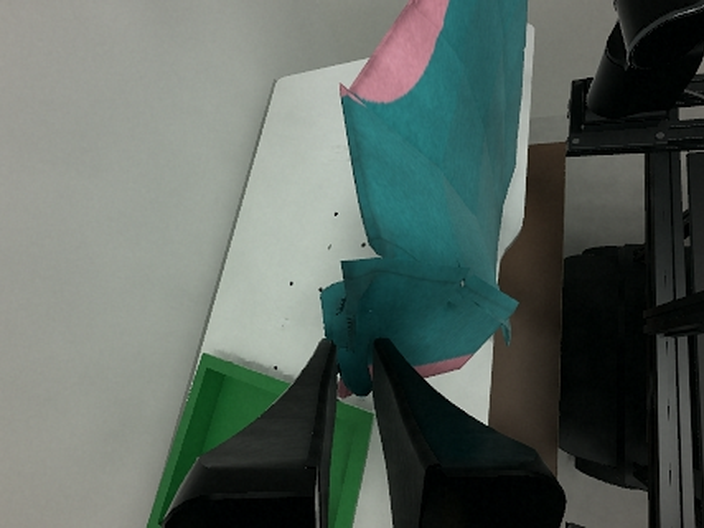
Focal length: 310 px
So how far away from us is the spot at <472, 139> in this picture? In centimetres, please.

From where the picture was taken, the spot at <472, 139> is about 22.4 cm away.

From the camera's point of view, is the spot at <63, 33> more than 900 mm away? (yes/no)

no

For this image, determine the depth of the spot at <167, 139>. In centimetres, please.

The spot at <167, 139> appears at a camera distance of 59.9 cm.

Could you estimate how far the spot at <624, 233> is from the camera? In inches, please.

Measured from the camera, the spot at <624, 233> is 41.7 in away.

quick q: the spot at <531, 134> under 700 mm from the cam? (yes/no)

no

